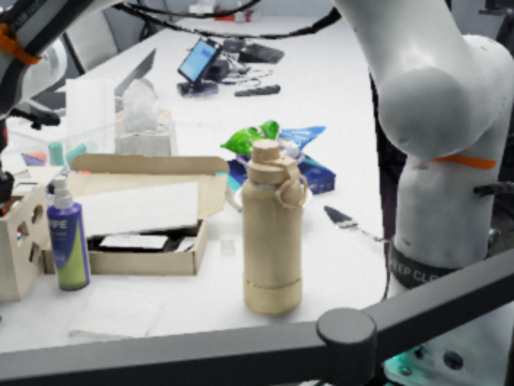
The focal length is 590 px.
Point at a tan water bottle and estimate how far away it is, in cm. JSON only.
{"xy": [282, 293], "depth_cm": 88.0}
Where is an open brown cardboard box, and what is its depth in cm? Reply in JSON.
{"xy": [187, 167], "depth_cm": 118.2}
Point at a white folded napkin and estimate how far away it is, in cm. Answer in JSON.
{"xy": [104, 310], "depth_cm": 89.0}
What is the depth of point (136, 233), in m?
1.05
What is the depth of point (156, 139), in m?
1.27
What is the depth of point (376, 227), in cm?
117.3
